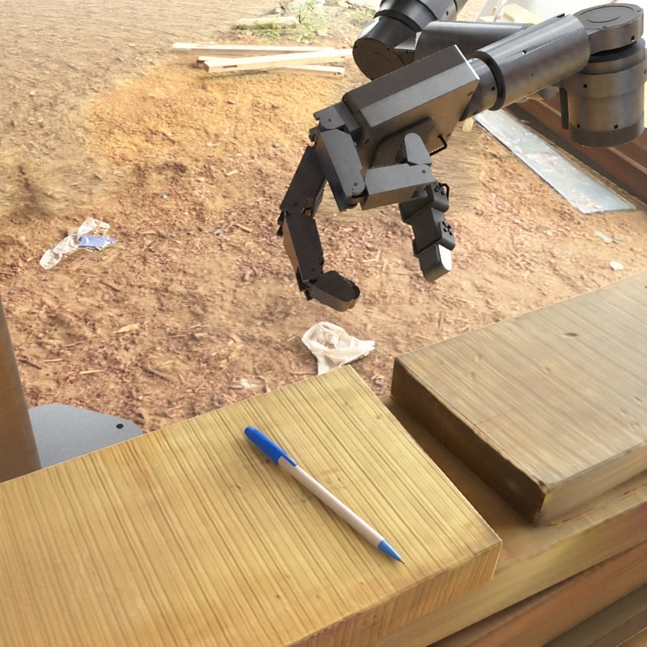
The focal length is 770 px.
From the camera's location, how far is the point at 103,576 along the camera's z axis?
0.46 meters

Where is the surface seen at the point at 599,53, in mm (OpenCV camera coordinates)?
(233, -228, 651)

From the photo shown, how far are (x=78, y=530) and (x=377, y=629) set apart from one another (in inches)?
7.68

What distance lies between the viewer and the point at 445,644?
21.81 inches

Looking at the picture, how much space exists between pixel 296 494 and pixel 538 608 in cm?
22.6

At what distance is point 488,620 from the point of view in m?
0.57

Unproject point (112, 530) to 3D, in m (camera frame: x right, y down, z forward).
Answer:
(-0.132, 0.129, 0.481)

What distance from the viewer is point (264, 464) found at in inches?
20.90

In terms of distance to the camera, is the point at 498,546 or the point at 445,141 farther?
the point at 445,141

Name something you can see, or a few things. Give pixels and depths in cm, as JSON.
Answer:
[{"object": "pen", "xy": [327, 496], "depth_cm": 50.2}, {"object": "thick wooden plank", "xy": [523, 390], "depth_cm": 60.4}, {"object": "white plastic bag", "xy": [329, 347], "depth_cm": 211.8}]

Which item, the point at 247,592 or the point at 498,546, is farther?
the point at 498,546

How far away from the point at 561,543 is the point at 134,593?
0.969ft

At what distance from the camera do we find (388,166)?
546 mm

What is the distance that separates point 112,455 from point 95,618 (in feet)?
0.41

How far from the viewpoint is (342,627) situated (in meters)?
0.45

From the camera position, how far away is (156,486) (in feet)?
1.68

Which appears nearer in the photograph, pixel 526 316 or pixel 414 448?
pixel 414 448

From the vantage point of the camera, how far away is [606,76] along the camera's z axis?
0.65 m
